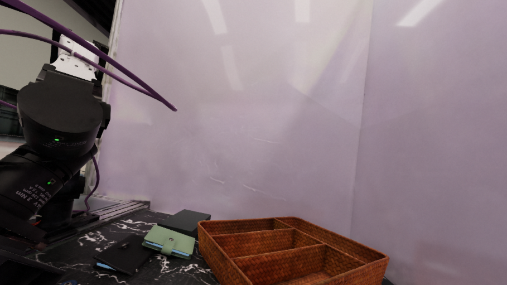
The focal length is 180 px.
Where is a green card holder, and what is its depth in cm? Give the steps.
Pixel: (172, 243)
Edges: (146, 235), (192, 250)
Size in pixels = sqrt((192 - 146)**2 + (250 - 235)**2) = 48 px
True size ~ 10.4 cm
Depth = focal length * true size / size in pixels = 180 * 10.4 / 48 = 39.0 cm
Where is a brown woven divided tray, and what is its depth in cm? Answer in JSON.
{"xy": [286, 255], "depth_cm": 33.4}
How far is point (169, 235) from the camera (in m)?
0.408
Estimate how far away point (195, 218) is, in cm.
54.4
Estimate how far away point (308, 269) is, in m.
0.366
